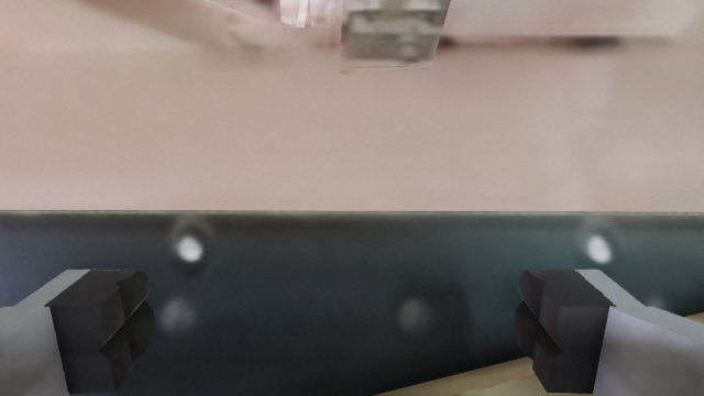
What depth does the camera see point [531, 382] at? 10.4 cm
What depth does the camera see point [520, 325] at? 9.0 cm
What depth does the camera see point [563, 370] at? 7.7 cm
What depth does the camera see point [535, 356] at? 8.3 cm
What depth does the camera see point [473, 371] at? 12.2 cm
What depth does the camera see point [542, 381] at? 8.0 cm
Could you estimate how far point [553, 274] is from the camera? 8.5 cm
